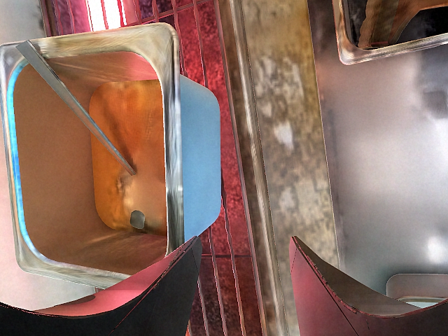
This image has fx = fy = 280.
hand lined up w/ the metal grate near (216,10) to within 3 centimeters? Return a boolean.
Answer: false
fingertips to the spoon near (48,75) under 29 centimeters? Return a boolean.
Answer: true
How much approach distance remains between the fingertips and the metal grate near (216,10)? Report lengths in centimetres.
Answer: 20.5 centimeters in the pointing direction.
Determine if the end effector, advanced 20 centimeters along its pointing direction, would still be short of the surface at (206,117). Return a boolean.
Answer: false
Estimate how far the surface at (293,108) sits to the left or right of the gripper tips. Report lengths in centimetres.
Answer: Looks like 4.2 centimeters right.
